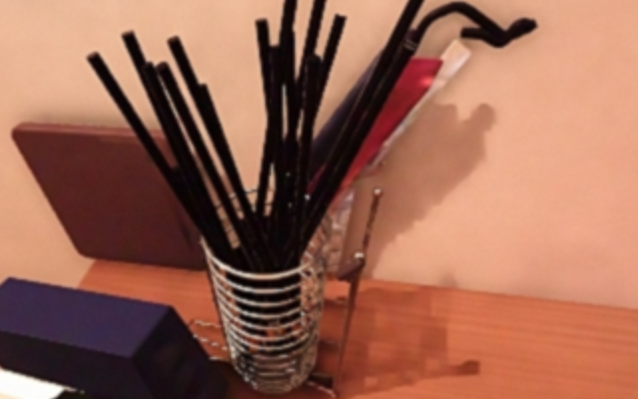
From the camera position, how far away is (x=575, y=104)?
0.267 meters

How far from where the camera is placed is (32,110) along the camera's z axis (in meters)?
0.289

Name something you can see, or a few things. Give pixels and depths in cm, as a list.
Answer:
- red packet (435, 74): 23.3 cm

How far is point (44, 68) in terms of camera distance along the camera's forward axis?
10.48 inches

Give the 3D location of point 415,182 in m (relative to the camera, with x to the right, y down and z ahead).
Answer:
(0.071, -0.011, 0.312)

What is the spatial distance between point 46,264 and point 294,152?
1.345 feet

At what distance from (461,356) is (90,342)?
0.286 m

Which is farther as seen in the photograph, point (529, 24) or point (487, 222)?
point (487, 222)

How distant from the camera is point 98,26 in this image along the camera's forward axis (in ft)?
0.808

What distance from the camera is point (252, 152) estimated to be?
0.994 ft

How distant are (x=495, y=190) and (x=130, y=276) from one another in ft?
1.121

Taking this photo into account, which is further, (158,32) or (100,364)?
(158,32)

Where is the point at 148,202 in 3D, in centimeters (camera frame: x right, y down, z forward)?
(-15.3, 0.3, 31.7)

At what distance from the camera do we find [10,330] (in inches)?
6.39

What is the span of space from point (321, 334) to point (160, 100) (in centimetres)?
25.3

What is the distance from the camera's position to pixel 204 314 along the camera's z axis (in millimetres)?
338

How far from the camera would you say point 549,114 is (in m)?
0.272

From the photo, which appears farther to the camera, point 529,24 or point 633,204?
point 633,204
